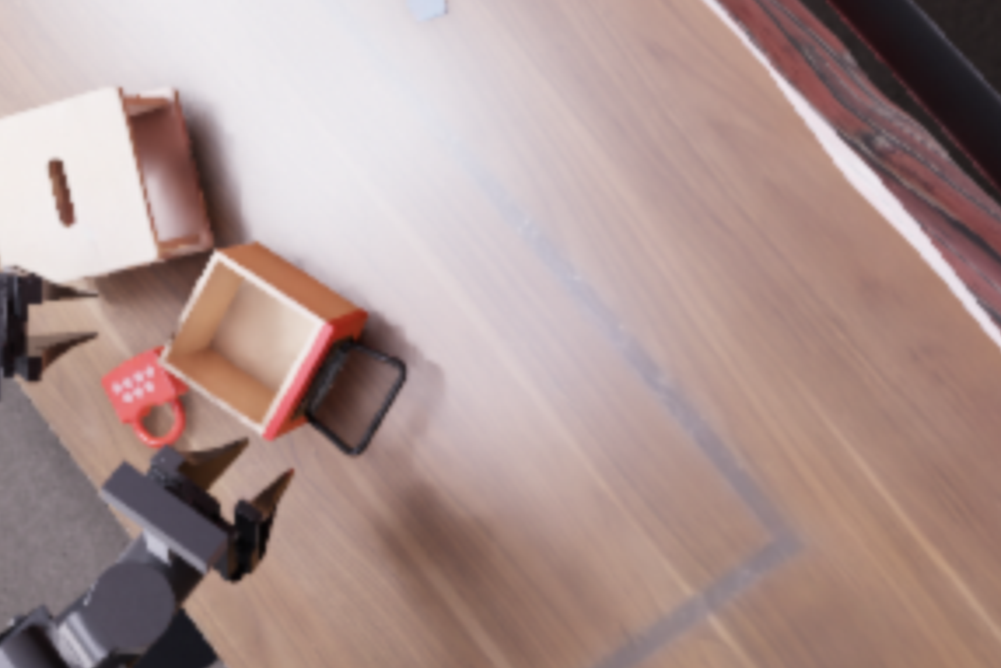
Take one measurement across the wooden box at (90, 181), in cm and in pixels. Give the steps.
True size ~ 15.0 cm
Opposite edges: (70, 98), (112, 272)
Size in the image = sqrt((112 - 70)**2 + (272 - 98)**2) = 179 px
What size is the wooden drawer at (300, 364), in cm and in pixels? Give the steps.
True size ~ 19.2 cm
Opposite edges: (192, 294), (384, 419)
Size in the image = sqrt((384 - 192)**2 + (419 - 294)**2) = 229 px
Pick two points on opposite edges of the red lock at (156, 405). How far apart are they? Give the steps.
True size ~ 8.5 cm
Opposite edges: (127, 360), (178, 439)
Size in the image = sqrt((178 - 127)**2 + (439 - 360)**2) = 94 px
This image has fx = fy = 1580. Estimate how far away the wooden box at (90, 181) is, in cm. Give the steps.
Depth = focal length * true size / size in the image = 1580 * 15.0 / 179 = 132.4 cm
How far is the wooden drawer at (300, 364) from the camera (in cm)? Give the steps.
Depth = focal length * true size / size in the image = 1580 * 19.2 / 229 = 132.5 cm
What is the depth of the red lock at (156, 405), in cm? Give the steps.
Depth = focal length * true size / size in the image = 1580 * 8.5 / 94 = 142.9 cm
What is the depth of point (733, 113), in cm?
123.7
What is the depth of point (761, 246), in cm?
123.9
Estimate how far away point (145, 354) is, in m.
1.418
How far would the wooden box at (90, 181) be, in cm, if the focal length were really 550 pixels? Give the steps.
Depth = focal length * true size / size in the image = 550 * 15.0 / 179 = 46.1 cm
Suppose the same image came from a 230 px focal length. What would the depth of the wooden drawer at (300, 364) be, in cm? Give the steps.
Depth = focal length * true size / size in the image = 230 * 19.2 / 229 = 19.3 cm
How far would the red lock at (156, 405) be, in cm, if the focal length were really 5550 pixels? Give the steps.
Depth = focal length * true size / size in the image = 5550 * 8.5 / 94 = 501.9 cm
